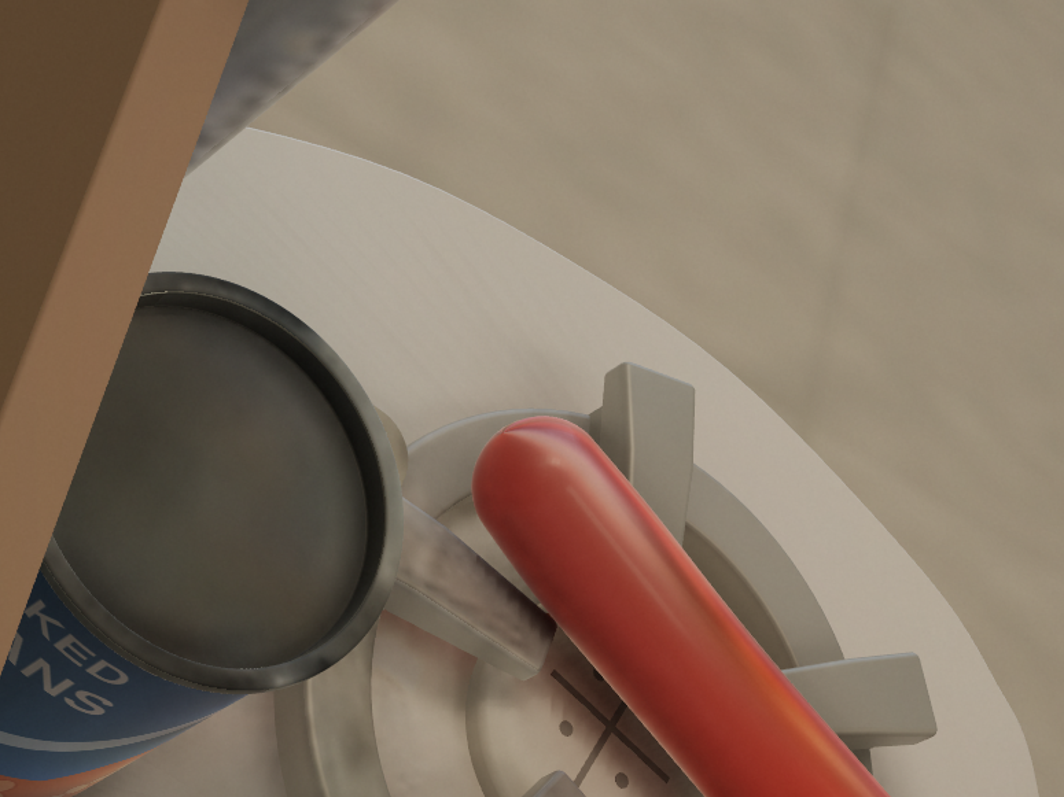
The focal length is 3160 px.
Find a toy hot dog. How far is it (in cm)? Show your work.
Position in the image: (663, 630)
Endpoints: (629, 706), (736, 617)
Apparent span = √((736 - 629)² + (706 - 617)²) = 139 px
Physical span ≈ 2.5 cm
Depth = focal length × physical span / apparent span = 3160 × 2.5 / 139 = 56.8 cm
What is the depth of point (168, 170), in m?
0.20
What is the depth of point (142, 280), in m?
0.20
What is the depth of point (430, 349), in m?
0.61
